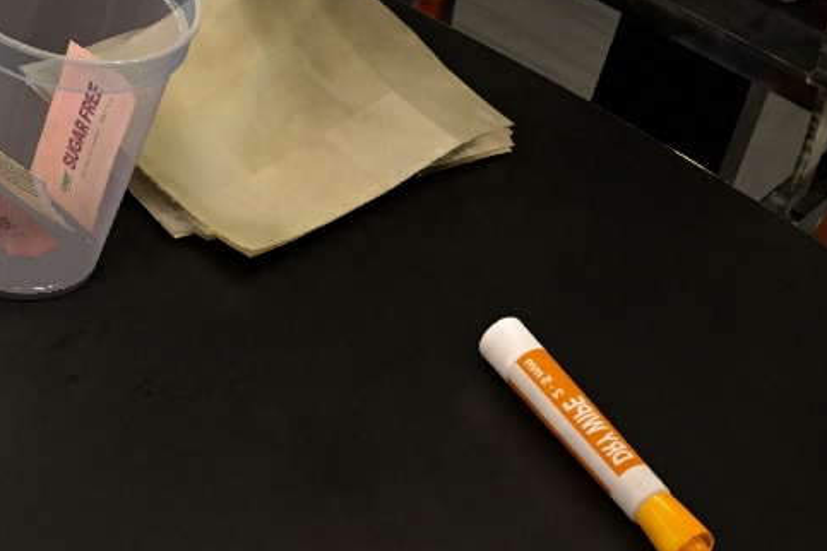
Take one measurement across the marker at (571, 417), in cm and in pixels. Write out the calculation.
Real size ≈ 1.7 cm
Edges: (553, 434), (590, 401)
Size in pixels = sqrt((590 - 553)^2 + (434 - 401)^2) = 50 px
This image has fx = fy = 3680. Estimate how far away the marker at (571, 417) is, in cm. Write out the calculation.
Distance = focal length * real size / size in pixels = 3680 * 1.7 / 50 = 125.1 cm
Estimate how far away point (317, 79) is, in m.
1.409
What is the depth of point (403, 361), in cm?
131.0
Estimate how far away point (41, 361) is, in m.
1.259
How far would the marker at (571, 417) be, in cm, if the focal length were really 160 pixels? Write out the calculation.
Distance = focal length * real size / size in pixels = 160 * 1.7 / 50 = 5.4 cm
